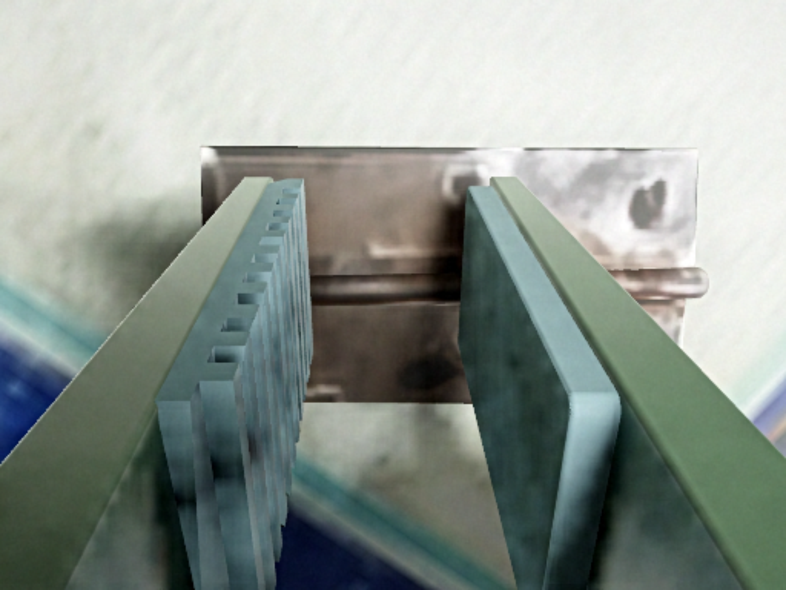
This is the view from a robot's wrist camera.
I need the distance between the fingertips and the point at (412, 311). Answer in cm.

1.4 centimeters

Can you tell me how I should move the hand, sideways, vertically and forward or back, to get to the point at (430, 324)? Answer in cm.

0.7 centimeters right; 1.3 centimeters down; 0.8 centimeters forward

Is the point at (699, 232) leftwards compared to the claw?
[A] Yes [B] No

[B]

